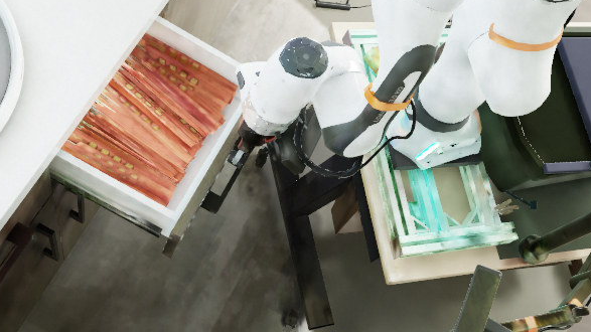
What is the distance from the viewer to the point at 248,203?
2048 mm

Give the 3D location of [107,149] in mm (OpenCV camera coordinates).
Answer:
(-349, -31, 1217)

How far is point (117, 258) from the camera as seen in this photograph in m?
1.875

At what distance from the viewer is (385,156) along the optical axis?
1350 millimetres

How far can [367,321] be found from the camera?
2.015m

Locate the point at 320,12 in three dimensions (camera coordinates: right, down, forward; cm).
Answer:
(9.2, -56.3, 240.4)

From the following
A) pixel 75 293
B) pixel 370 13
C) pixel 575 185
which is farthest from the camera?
pixel 370 13

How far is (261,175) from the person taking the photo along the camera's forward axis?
2096 mm

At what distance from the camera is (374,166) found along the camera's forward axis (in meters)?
1.375

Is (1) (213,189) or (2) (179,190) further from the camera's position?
(1) (213,189)

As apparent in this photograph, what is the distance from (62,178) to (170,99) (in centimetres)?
25.6

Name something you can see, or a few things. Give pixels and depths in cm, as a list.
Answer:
- orange-red packet (230, 85): 134.3 cm

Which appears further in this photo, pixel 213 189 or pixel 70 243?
pixel 213 189

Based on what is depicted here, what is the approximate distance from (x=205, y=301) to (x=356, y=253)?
0.507 m

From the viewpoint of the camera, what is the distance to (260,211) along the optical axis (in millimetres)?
2049

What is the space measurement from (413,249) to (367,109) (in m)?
0.452

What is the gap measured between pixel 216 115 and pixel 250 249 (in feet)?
2.499

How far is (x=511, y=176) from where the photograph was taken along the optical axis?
1373mm
